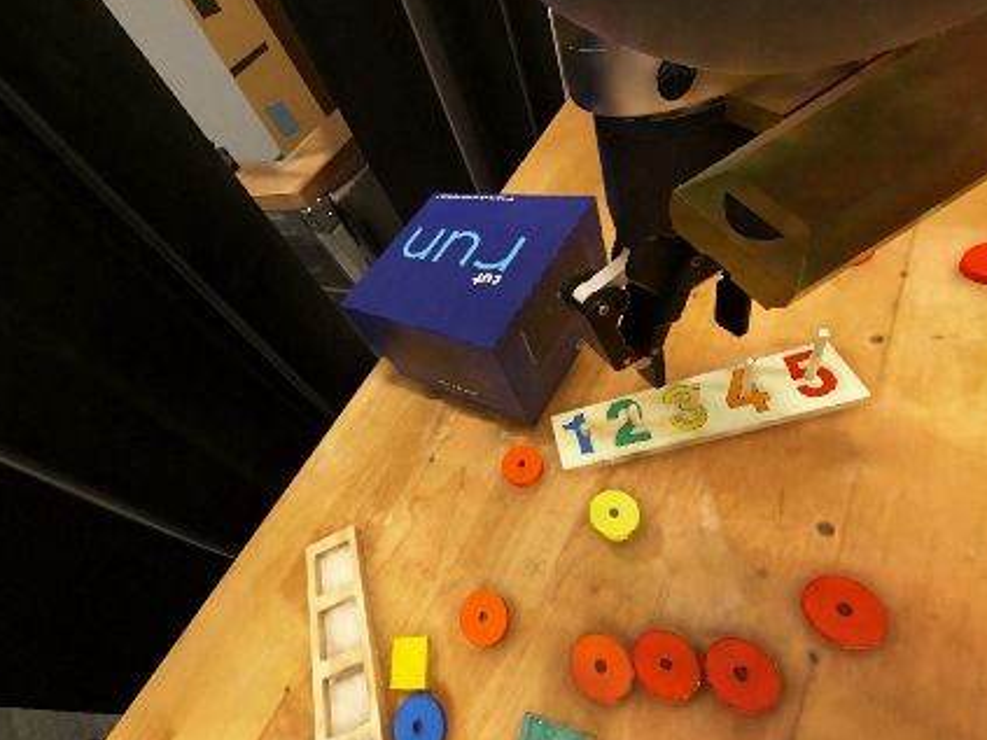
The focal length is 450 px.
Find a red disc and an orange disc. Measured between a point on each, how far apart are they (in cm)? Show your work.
Red disc: pixel (869, 615), depth: about 24.9 cm
Orange disc: pixel (617, 659), depth: about 28.3 cm
Difference in the image plane: about 13.5 cm
Depth difference = 28.3 - 24.9 = 3.4 cm
Total distance = sqrt(difference in the image plane^2 + depth difference^2) = sqrt(13.5^2 + 3.4^2) = 13.9 cm
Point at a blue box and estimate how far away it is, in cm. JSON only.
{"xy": [505, 297], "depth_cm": 35.0}
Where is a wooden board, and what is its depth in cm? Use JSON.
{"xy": [339, 594], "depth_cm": 38.3}
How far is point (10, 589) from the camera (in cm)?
43.9
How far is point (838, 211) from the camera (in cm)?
10.5
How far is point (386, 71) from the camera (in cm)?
64.1
